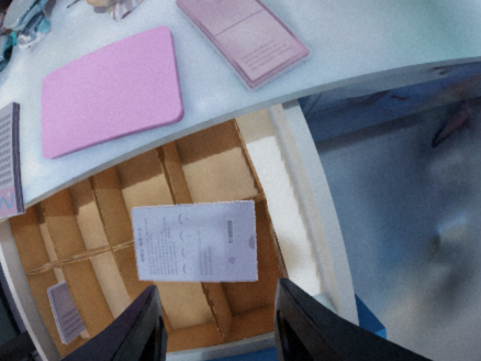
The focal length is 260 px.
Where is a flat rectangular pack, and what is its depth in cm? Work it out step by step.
Pixel: (170, 256)
Endpoints: (192, 203), (196, 281)
Apparent size = sqrt((196 - 192)^2 + (281 - 203)^2) = 78 px
Physical size: about 9.7 cm
Distance from the camera = focal length * physical size / apparent size = 260 * 9.7 / 78 = 32.3 cm
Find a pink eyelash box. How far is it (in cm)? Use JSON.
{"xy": [216, 19], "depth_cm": 21.2}
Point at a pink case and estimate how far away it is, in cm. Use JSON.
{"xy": [144, 95], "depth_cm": 22.6}
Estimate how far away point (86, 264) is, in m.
0.421
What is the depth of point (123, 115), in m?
0.231
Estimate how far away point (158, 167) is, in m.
0.406
